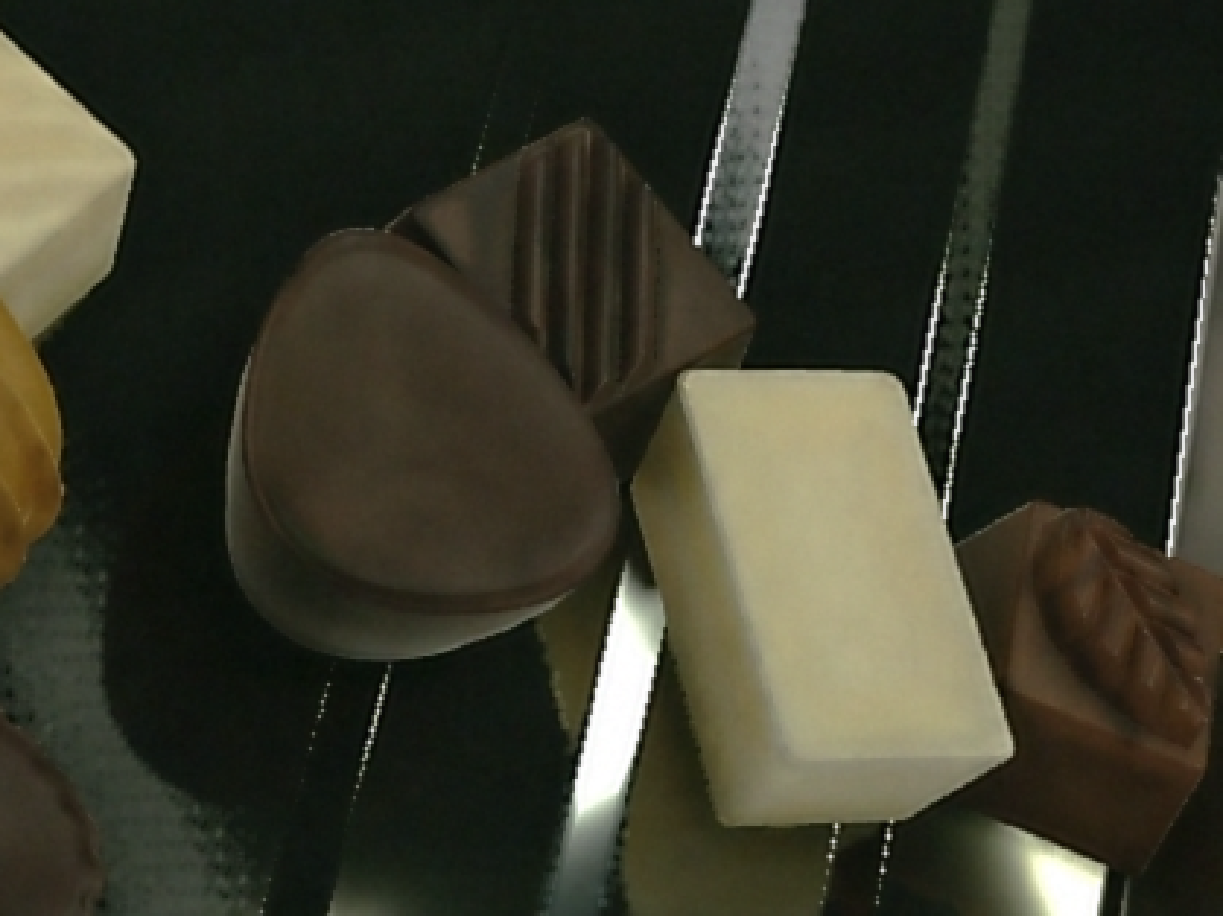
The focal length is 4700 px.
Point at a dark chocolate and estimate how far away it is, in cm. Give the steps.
Position in the image: (500, 506)
Edge pixels: (256, 338), (533, 615)
Apparent size = √((533 − 256)² + (615 − 338)²) = 392 px
True size ≈ 3.1 cm
Depth = focal length × true size / apparent size = 4700 × 3.1 / 392 = 37.2 cm
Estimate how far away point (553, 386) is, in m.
0.377
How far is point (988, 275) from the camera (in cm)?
42.6
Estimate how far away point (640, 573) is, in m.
0.393
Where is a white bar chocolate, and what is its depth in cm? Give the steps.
Position in the image: (847, 663)
Edge pixels: (754, 371), (876, 819)
Apparent size = √((876 − 754)² + (819 − 371)²) = 464 px
True size ≈ 3.8 cm
Depth = focal length × true size / apparent size = 4700 × 3.8 / 464 = 38.5 cm
